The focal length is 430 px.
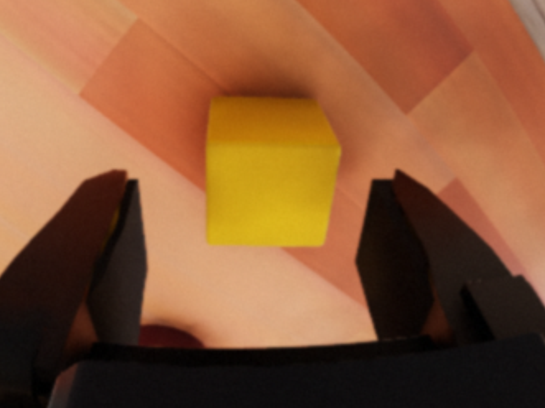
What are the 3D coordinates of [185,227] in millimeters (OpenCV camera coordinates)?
(-28, 8, 138)

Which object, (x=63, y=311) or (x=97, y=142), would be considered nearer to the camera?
(x=63, y=311)

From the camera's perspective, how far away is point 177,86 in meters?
0.111

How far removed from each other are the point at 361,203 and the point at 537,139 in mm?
69

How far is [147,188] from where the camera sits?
0.422 feet

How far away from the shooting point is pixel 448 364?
0.020 m

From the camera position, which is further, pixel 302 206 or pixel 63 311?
pixel 302 206

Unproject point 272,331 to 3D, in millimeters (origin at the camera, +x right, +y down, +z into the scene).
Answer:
(1, 53, 173)

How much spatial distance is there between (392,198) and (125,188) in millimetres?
51

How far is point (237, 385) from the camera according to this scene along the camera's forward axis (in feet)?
0.061

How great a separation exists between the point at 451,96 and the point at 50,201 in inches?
5.21

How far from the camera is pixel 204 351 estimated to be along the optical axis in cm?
5.6

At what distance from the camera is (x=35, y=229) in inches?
5.30

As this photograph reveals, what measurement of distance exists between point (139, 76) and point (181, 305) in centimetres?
9.0

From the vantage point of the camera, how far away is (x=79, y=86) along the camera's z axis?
0.108 metres

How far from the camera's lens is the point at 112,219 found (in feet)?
0.221

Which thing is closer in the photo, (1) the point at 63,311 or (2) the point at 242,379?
(2) the point at 242,379
